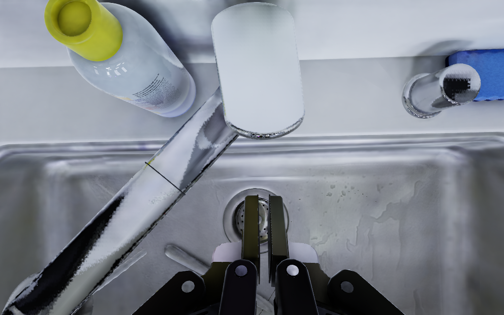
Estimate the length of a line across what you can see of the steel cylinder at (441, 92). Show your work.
Real span: about 4.2 cm
Endpoints: (433, 72), (448, 108)
Span in pixels = sqrt((448 - 433)^2 + (108 - 72)^2) = 39 px
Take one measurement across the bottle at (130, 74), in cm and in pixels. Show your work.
Real span: about 5.7 cm
Endpoints: (114, 96), (159, 35)
Span in pixels = sqrt((159 - 114)^2 + (96 - 35)^2) = 76 px
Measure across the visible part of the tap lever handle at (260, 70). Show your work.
Real span: about 4.4 cm
Endpoints: (218, 76), (299, 65)
Span in pixels = sqrt((299 - 218)^2 + (76 - 65)^2) = 82 px
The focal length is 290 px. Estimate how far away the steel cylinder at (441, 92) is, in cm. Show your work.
Depth = focal length * real span / span in pixels = 290 * 4.2 / 39 = 31.2 cm
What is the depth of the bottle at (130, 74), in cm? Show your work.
Depth = focal length * real span / span in pixels = 290 * 5.7 / 76 = 21.8 cm
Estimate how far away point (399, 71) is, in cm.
35.8
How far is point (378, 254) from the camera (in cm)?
50.0
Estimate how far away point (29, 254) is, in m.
0.451
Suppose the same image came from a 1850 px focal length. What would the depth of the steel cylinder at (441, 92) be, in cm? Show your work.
Depth = focal length * real span / span in pixels = 1850 * 4.2 / 39 = 199.2 cm
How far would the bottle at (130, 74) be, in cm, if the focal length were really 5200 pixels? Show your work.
Depth = focal length * real span / span in pixels = 5200 * 5.7 / 76 = 390.0 cm
